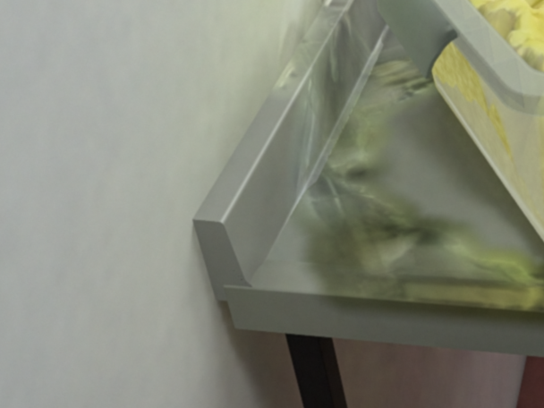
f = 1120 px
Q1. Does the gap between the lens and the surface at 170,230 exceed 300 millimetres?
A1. yep

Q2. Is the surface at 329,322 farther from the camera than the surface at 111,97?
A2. yep

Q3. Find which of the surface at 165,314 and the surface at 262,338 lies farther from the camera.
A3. surface at 262,338

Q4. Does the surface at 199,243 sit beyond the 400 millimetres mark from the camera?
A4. yep

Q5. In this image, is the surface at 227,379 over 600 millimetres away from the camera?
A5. yep

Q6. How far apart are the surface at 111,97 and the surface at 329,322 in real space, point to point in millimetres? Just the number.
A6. 216

